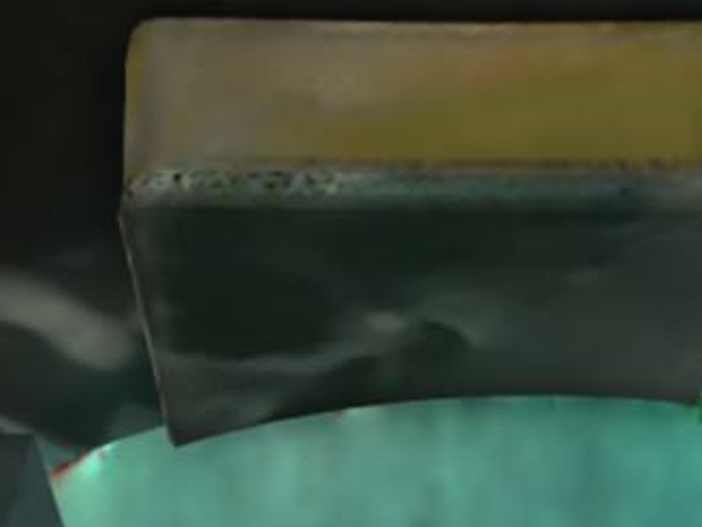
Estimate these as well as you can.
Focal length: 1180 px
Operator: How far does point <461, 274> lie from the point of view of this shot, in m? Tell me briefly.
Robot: Point <461, 274> has a depth from the camera of 0.140 m.
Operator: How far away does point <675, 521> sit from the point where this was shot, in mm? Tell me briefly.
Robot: Point <675, 521> lies at roughly 153 mm from the camera.
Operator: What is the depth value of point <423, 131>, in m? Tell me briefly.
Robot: From the lens, point <423, 131> is about 0.135 m away.
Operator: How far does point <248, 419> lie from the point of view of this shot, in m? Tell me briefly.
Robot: The distance from the camera to point <248, 419> is 0.164 m.
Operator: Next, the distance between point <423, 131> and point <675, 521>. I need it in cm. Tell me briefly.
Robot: The Euclidean distance from point <423, 131> to point <675, 521> measures 6.2 cm.
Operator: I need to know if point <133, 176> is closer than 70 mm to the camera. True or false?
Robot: False.
